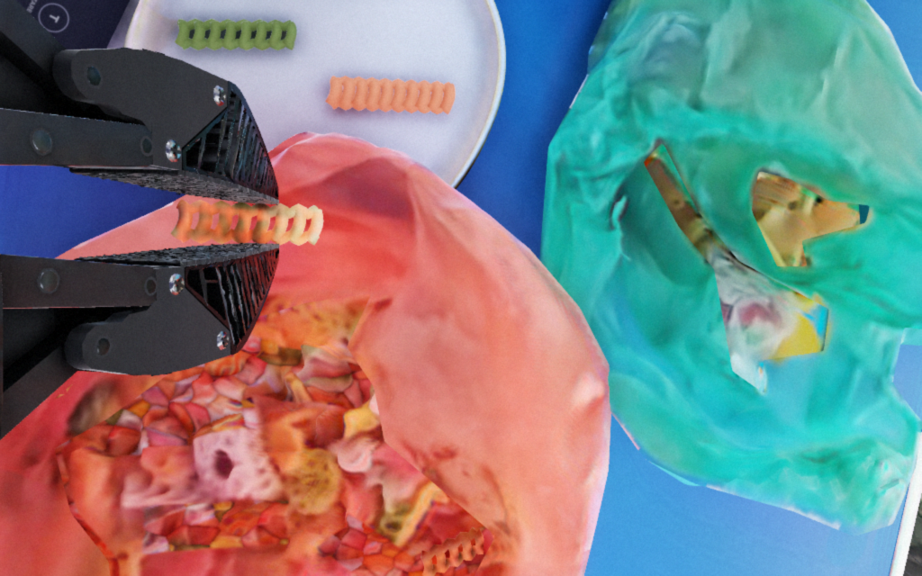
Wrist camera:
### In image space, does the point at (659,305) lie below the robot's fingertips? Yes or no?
Yes.

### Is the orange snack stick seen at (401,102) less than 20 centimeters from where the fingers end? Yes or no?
Yes.

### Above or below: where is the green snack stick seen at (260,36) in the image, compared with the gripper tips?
Above.

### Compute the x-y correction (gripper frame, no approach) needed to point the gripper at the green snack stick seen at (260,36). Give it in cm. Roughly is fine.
Left by 3 centimeters, then up by 8 centimeters.

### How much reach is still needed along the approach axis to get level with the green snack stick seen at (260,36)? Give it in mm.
59 millimeters.

